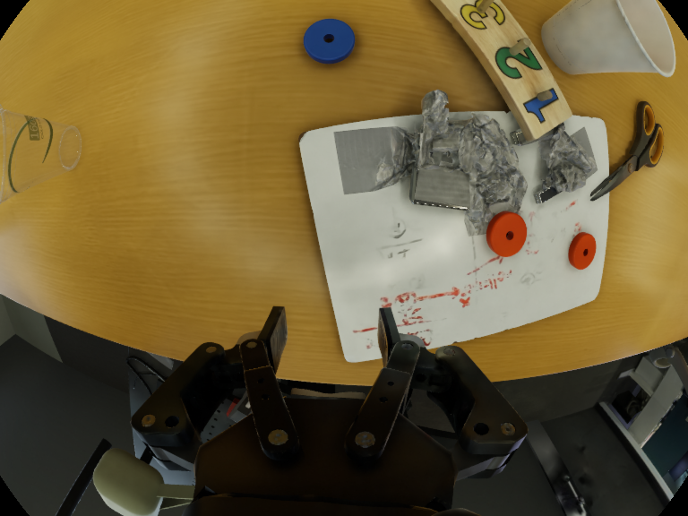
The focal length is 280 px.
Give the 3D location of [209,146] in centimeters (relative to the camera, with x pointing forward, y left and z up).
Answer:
(19.3, 10.7, 8.9)

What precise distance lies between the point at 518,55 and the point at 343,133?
0.152m

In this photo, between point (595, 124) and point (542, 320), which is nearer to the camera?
point (595, 124)

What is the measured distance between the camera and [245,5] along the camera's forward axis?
0.152 metres

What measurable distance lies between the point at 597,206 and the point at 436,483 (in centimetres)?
29.1

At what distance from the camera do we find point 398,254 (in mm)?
214

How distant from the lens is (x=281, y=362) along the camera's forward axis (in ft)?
0.853

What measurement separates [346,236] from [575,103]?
0.257m

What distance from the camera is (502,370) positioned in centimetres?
26.9

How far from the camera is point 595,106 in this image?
171 millimetres

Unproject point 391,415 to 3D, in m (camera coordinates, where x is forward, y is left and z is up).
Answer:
(0.079, -0.015, -0.050)

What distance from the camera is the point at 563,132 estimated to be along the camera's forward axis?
166 mm

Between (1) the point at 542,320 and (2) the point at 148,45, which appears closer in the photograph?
(2) the point at 148,45

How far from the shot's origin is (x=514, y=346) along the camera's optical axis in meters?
0.258

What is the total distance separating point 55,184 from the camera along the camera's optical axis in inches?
7.65

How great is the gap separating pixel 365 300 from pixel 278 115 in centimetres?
16.1
